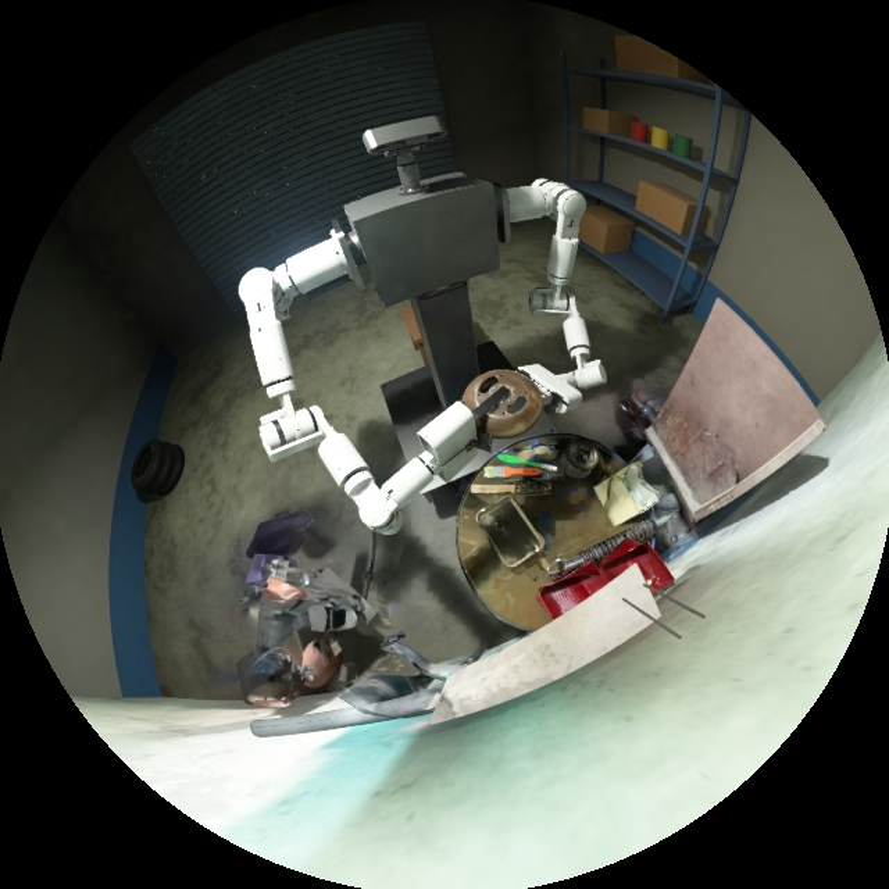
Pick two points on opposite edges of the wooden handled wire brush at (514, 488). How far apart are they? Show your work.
Physical size ≈ 22.5 cm
Edges: (471, 488), (551, 488)
Size in pixels = 551 − 471 = 80 px
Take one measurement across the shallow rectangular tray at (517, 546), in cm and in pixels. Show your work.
Physical size ≈ 12.2 cm
Edges: (490, 543), (529, 517)
Size in pixels = √((529 − 490)² + (543 − 517)²) = 47 px
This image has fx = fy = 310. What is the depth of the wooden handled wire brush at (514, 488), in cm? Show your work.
Distance from the camera = focal length × physical size ÷ size in pixels = 310 × 22.5 ÷ 80 = 87.2 cm
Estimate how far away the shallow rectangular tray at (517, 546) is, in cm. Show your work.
Distance from the camera = focal length × physical size ÷ size in pixels = 310 × 12.2 ÷ 47 = 80.5 cm
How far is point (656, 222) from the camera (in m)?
1.272
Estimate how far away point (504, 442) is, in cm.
114.3
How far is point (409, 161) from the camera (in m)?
0.447
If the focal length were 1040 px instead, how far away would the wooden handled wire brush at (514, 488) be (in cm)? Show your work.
Distance from the camera = focal length × physical size ÷ size in pixels = 1040 × 22.5 ÷ 80 = 292.5 cm
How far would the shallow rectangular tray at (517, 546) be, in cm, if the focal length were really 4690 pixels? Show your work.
Distance from the camera = focal length × physical size ÷ size in pixels = 4690 × 12.2 ÷ 47 = 1217.4 cm
